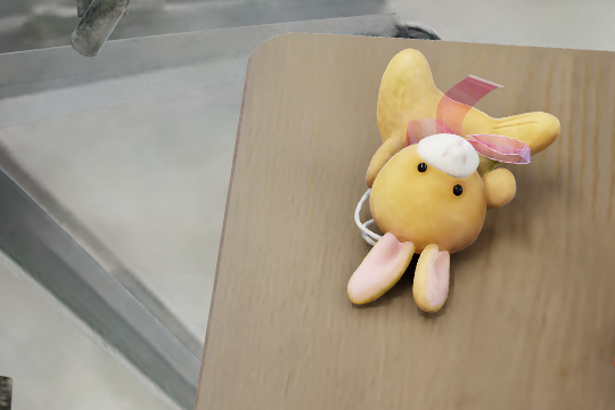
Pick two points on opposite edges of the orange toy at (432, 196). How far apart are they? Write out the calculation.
Actual size: about 6.8 cm
Edges: (398, 281), (481, 78)
Size in pixels = sqrt((481 - 398)^2 + (281 - 78)^2) = 219 px
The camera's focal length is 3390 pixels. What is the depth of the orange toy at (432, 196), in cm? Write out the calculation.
Depth = focal length * actual size / size in pixels = 3390 * 6.8 / 219 = 105.3 cm
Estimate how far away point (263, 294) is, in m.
1.053
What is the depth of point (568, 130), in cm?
111.5
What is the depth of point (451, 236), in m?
1.056
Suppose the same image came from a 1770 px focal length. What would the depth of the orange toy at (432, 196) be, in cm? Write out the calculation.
Depth = focal length * actual size / size in pixels = 1770 * 6.8 / 219 = 55.0 cm
